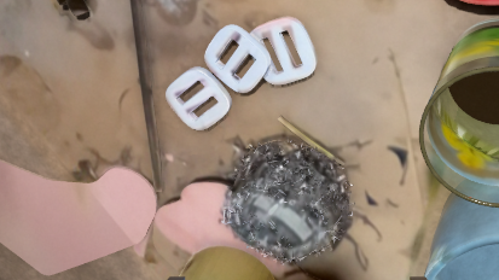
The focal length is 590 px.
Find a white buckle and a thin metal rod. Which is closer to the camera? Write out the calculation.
White buckle: pixel (242, 54), depth ≈ 35.5 cm
Thin metal rod: pixel (152, 149), depth ≈ 40.8 cm
Compare the depths: 35.5 < 40.8
Closer to the camera: white buckle
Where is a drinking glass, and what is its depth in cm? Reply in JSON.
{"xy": [498, 127], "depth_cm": 32.0}
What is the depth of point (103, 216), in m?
0.454
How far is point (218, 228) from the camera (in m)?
0.428
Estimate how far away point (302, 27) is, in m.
0.347
